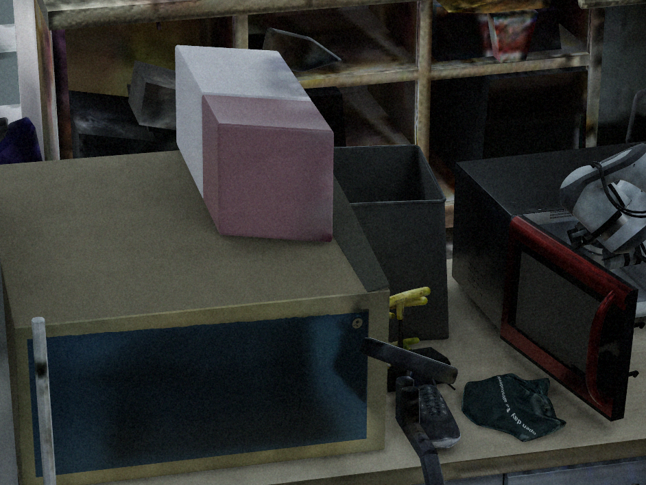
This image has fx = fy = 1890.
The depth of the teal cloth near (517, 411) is 12 ft.
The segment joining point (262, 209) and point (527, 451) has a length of 2 ft.
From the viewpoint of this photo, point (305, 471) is 11 ft away.
